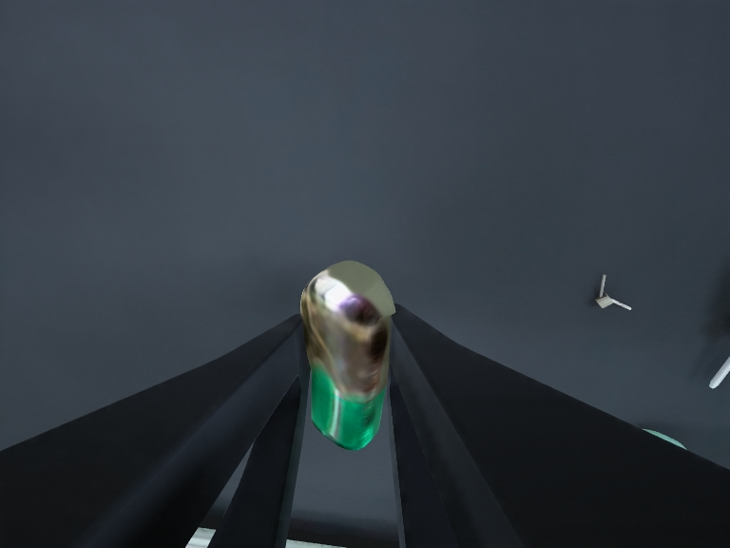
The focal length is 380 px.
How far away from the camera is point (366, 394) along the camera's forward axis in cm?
7.5

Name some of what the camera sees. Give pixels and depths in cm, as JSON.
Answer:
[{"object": "green lighter", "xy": [343, 404], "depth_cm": 7.9}]

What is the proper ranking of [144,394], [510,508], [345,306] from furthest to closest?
[345,306], [144,394], [510,508]

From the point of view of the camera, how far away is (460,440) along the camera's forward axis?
0.028m

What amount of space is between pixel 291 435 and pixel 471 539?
0.168 ft

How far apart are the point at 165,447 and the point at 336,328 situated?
4.2 cm

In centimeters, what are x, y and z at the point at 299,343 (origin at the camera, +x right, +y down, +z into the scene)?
(-1.3, 1.4, 7.6)

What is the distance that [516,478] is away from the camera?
0.074 ft

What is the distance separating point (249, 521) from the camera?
0.202ft

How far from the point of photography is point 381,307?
0.070 m

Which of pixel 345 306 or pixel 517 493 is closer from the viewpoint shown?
pixel 517 493

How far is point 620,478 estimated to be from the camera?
0.074ft

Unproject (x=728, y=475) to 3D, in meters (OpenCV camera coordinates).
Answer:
(0.022, 0.012, 0.023)

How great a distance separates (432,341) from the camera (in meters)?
0.052

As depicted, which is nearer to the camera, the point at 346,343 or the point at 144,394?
the point at 144,394

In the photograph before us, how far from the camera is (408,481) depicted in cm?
6.3
